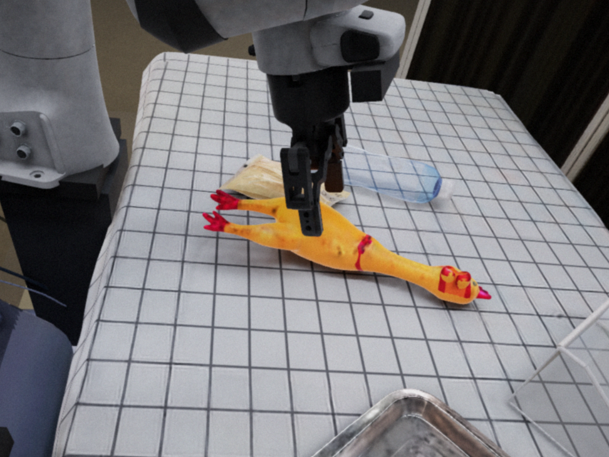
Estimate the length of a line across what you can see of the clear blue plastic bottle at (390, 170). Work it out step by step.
Actual size ≈ 5.2 cm
Opposite edges: (385, 194), (394, 156)
Size in the image = √((394 - 385)² + (194 - 156)²) = 39 px
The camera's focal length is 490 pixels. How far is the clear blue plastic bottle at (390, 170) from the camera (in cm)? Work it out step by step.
Distance = focal length × actual size / size in the image = 490 × 5.2 / 39 = 65.3 cm
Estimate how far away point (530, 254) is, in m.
0.667
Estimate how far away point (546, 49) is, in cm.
119.8
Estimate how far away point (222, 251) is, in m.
0.590
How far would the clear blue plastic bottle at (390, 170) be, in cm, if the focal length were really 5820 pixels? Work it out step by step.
Distance = focal length × actual size / size in the image = 5820 × 5.2 / 39 = 776.0 cm
